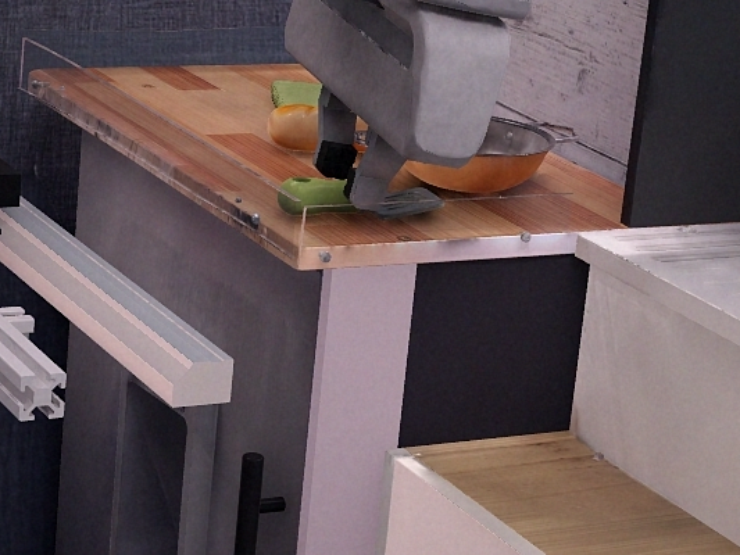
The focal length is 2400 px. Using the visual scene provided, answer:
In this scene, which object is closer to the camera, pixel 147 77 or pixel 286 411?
pixel 286 411

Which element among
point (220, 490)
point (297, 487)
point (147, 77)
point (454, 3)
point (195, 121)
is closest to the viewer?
point (454, 3)

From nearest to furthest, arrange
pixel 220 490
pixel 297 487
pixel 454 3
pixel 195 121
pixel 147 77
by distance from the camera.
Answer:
pixel 454 3
pixel 297 487
pixel 220 490
pixel 195 121
pixel 147 77

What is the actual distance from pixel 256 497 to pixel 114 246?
0.860ft

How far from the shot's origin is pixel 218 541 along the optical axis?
1.37 m

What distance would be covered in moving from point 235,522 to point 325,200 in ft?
0.67

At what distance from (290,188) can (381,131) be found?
0.255 ft

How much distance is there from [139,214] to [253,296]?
159mm

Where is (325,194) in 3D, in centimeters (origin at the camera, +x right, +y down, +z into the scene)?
(-2.3, -4.4, 126.4)

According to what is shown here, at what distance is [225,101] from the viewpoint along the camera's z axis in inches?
59.30

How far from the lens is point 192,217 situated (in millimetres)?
1374

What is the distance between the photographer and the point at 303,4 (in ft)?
4.31

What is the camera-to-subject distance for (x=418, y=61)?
116.0 centimetres

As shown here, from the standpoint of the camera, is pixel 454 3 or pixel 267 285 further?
pixel 267 285

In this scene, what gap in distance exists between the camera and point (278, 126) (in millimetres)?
1393

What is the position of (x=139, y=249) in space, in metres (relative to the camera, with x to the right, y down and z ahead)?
(-0.139, -0.017, 1.443)

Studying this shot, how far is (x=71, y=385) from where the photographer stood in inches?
61.20

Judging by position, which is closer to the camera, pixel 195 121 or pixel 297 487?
pixel 297 487

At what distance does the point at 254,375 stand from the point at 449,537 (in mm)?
160

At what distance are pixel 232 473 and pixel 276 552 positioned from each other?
65 mm

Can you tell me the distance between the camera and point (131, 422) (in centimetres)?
144.9

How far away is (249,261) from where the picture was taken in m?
1.31

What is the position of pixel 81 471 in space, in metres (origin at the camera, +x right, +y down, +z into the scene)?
(-0.186, 0.125, 1.548)
